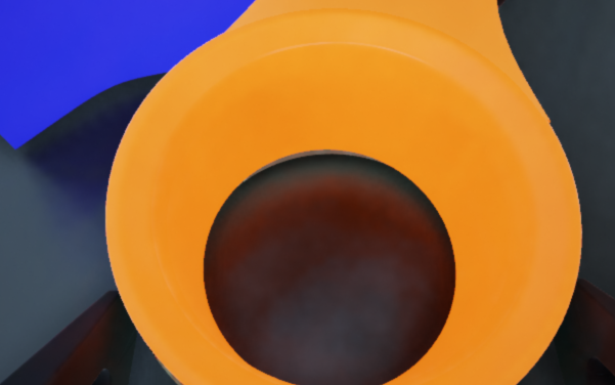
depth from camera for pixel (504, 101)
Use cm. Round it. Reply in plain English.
About 10 cm.

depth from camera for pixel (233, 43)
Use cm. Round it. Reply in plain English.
About 10 cm.

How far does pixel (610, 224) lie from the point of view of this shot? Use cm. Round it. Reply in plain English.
The depth is 14 cm.

